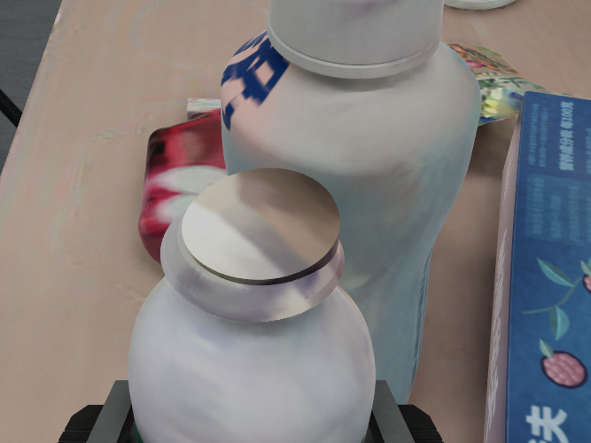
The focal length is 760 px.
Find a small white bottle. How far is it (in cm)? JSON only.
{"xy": [243, 399], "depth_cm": 10.8}
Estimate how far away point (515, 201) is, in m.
0.284
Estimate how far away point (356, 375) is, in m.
0.116
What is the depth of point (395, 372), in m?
0.239
